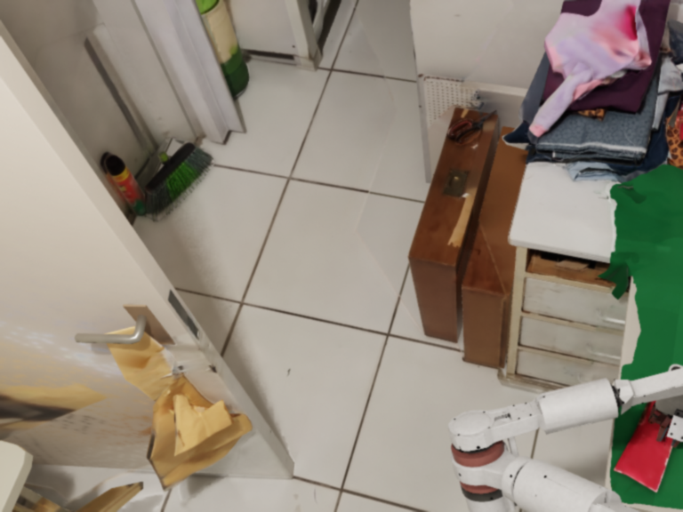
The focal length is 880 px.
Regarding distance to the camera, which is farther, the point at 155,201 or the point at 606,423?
the point at 155,201

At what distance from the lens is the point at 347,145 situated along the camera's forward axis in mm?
2875

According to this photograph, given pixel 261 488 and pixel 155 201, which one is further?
pixel 155 201

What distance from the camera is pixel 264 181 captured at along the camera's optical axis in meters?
2.850

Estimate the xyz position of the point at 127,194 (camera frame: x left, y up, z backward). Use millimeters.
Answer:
(663, 192, -2734)

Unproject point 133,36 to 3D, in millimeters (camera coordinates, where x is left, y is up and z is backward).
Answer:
(596, 631, -2531)

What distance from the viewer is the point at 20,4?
7.067ft

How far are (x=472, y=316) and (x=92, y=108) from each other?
1244 millimetres

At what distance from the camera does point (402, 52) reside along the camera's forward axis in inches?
119.25

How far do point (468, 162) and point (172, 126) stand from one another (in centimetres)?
114.2

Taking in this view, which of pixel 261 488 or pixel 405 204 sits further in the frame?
pixel 405 204

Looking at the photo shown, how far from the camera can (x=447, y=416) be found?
240.0 centimetres

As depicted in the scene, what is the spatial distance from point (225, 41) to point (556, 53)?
143.5 cm

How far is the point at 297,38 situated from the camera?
292.7 centimetres

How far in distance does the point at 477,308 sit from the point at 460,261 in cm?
12.3

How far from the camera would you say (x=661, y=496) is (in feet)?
4.672

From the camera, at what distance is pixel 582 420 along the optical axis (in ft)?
3.742

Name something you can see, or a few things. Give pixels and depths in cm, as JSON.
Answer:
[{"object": "crumpled yellow cloth", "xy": [207, 428], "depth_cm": 175.0}, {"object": "lilac garment", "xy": [614, 39], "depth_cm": 157.8}]
